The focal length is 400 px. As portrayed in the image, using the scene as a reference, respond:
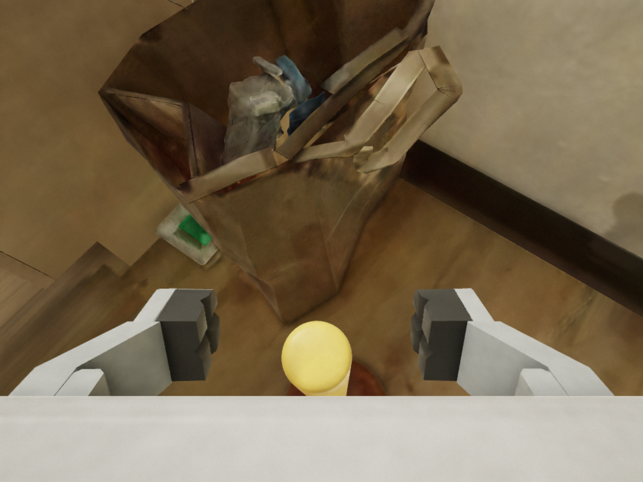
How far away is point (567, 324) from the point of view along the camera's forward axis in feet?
2.028

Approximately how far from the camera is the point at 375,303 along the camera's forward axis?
646mm

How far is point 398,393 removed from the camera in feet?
1.928

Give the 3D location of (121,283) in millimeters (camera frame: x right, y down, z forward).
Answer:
(-340, 72, 681)

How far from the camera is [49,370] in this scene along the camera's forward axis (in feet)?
0.244

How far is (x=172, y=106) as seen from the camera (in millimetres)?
362

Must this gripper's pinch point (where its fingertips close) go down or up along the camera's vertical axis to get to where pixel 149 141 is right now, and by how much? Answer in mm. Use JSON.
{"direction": "up", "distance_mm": 125}

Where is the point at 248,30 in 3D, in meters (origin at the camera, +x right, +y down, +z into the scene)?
(-0.085, -0.244, 0.463)

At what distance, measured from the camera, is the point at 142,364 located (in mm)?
89

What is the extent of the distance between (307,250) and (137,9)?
0.335 m

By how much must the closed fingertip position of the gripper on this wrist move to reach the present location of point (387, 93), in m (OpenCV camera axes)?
(0.047, -0.120, 0.164)

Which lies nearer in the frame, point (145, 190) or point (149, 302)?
point (149, 302)

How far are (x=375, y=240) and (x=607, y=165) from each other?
341 mm

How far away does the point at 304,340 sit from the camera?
119 millimetres

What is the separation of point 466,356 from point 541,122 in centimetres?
48.6

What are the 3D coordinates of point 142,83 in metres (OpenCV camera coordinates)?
(-0.178, -0.158, 0.399)

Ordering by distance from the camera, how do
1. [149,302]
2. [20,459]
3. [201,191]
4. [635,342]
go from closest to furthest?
1. [20,459]
2. [149,302]
3. [201,191]
4. [635,342]

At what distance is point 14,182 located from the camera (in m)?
0.449

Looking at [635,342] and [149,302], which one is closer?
[149,302]

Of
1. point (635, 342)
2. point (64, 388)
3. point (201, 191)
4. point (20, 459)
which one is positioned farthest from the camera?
point (635, 342)

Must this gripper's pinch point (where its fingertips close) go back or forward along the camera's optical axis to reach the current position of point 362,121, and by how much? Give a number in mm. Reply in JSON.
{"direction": "forward", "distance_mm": 165}

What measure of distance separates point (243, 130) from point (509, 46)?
0.999 ft

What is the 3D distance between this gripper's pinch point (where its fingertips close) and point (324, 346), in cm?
1.4

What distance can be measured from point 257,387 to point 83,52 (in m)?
0.484

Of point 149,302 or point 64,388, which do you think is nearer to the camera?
point 64,388

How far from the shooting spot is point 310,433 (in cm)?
5.2

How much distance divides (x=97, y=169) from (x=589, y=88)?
0.591 m
